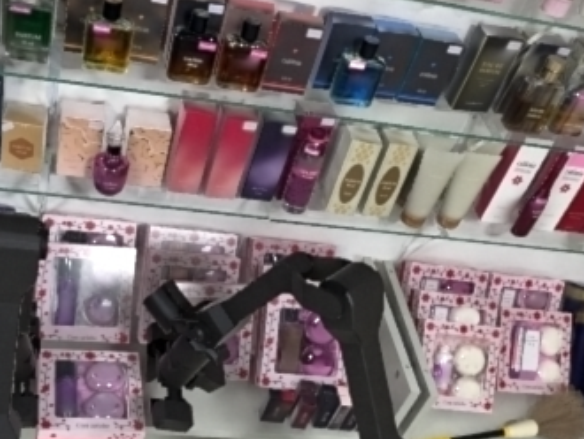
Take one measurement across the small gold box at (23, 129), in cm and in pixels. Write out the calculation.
Real size ~ 10.0 cm
Edges: (21, 169), (25, 106)
Size in pixels = sqrt((25 - 21)**2 + (169 - 106)**2) = 63 px
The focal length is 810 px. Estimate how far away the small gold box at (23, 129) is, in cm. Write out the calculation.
Distance = focal length * real size / size in pixels = 810 * 10.0 / 63 = 128.6 cm
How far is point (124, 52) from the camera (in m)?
1.163
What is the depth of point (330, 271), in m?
1.016
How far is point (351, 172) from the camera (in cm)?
136.2
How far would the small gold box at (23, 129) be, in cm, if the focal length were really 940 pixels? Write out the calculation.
Distance = focal length * real size / size in pixels = 940 * 10.0 / 63 = 149.2 cm
